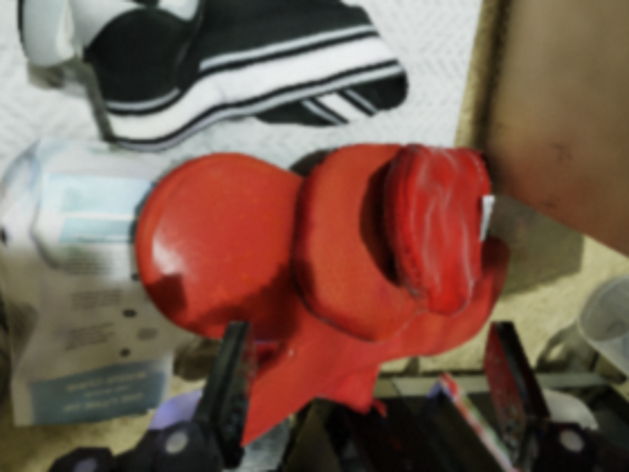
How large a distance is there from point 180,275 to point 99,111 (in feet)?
0.395

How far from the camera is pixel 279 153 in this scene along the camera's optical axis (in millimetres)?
324

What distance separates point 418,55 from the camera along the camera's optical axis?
32.1 centimetres

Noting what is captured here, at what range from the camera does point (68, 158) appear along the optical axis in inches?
9.97

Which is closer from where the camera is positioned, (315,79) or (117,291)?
(315,79)

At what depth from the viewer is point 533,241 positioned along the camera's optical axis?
47.6 cm

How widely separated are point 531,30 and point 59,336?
38.8 cm

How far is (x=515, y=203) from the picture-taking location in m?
0.436

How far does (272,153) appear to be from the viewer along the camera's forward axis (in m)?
0.322

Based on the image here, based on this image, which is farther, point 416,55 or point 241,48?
point 416,55

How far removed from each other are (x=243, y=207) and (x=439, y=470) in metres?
0.291

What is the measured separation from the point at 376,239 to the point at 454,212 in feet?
0.269

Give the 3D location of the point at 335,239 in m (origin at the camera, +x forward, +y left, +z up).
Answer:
(0.277, -0.016, -0.001)

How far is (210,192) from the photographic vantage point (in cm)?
24.9

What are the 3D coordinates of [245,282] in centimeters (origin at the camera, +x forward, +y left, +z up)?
(26.2, 3.9, -2.6)

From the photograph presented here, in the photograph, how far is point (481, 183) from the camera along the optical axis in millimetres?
353
